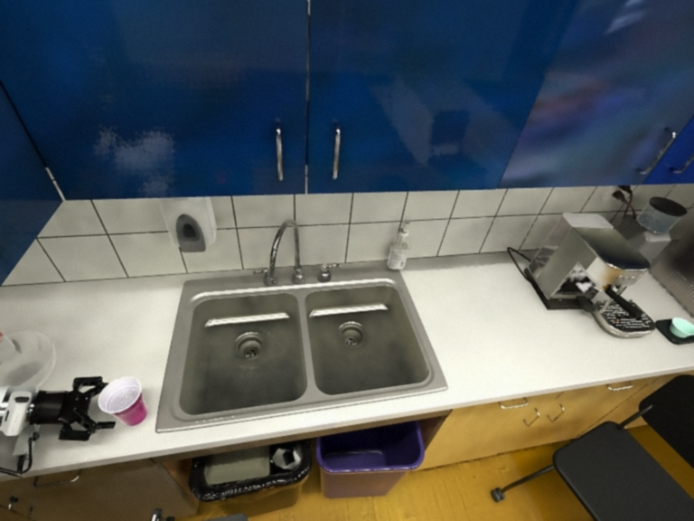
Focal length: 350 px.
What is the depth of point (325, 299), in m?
1.356
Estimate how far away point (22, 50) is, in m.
0.496
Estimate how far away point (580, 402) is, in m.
1.372
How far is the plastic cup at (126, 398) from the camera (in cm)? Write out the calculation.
True size ≈ 12.5 cm
Edges: (105, 386), (147, 411)
Size in pixels = √((147 - 105)² + (411 - 386)²) = 49 px
Depth = focal length × true size / size in pixels = 350 × 12.5 / 49 = 89.3 cm
